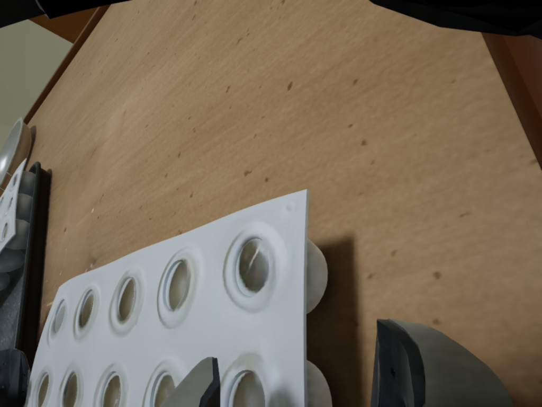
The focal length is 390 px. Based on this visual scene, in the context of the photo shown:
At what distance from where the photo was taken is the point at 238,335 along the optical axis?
0.535ft

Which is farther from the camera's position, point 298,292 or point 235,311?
point 235,311

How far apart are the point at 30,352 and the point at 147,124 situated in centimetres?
30.0

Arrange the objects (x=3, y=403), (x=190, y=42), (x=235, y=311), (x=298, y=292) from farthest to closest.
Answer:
(x=190, y=42), (x=3, y=403), (x=235, y=311), (x=298, y=292)

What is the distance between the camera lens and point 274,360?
14.5 centimetres

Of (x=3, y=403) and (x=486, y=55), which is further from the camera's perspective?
(x=3, y=403)

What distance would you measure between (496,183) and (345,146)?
0.264ft

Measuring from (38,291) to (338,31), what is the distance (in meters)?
0.493

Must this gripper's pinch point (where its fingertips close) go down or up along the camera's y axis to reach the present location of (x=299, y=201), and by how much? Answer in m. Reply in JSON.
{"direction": "up", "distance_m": 0.056}

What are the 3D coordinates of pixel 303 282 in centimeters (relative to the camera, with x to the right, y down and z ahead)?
(1.2, 3.0, 14.7)

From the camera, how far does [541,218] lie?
0.138 metres

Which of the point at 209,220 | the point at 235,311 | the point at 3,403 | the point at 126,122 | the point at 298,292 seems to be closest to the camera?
the point at 298,292

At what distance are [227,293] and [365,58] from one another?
15.1cm

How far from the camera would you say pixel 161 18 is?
19.74 inches

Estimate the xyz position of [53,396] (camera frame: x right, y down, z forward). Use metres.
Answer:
(-0.153, 0.136, 0.276)

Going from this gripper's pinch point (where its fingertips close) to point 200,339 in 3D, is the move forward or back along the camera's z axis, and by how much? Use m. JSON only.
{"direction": "forward", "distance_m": 0.051}

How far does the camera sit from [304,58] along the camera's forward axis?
0.263 meters

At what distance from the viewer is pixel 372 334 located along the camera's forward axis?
170mm

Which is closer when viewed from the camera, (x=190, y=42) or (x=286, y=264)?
(x=286, y=264)

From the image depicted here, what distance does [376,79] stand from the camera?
0.213 metres

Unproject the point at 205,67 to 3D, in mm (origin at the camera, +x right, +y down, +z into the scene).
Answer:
(-62, -128, 368)

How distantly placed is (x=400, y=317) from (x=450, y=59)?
0.121 m

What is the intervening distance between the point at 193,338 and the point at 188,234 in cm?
5.7

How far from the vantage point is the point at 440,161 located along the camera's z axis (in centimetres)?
17.2

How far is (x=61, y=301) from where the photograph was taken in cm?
32.7

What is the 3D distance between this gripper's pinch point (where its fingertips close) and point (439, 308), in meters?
0.067

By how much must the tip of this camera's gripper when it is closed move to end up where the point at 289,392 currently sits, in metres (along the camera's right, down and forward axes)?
(0.000, 0.010, 0.009)
